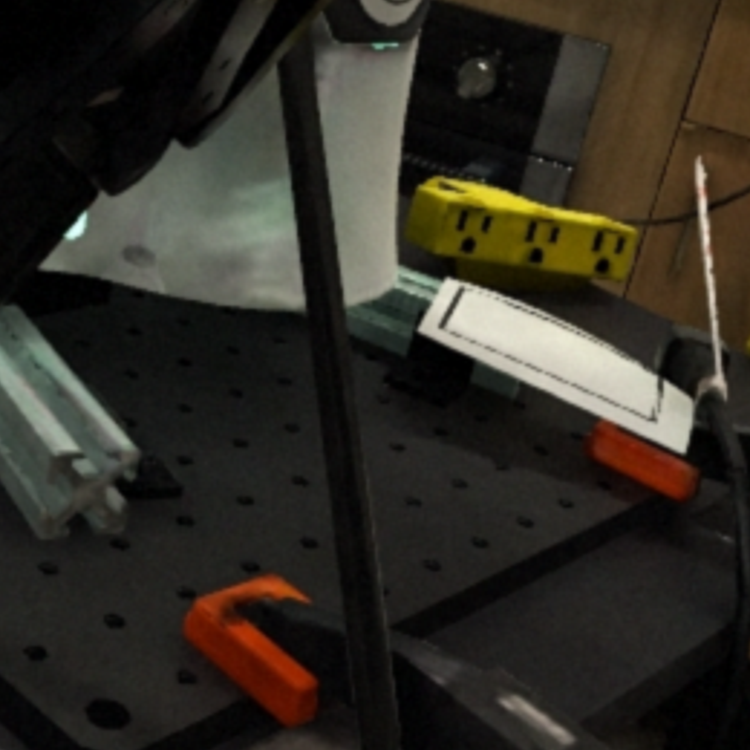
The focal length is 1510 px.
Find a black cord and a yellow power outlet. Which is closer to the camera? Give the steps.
Black cord: at (748, 535), depth ≈ 46.4 cm
Yellow power outlet: at (460, 232), depth ≈ 68.8 cm
Comparison: 46.4 < 68.8
Answer: black cord
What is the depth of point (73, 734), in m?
0.329
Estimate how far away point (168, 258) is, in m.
0.451
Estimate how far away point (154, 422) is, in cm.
47.8
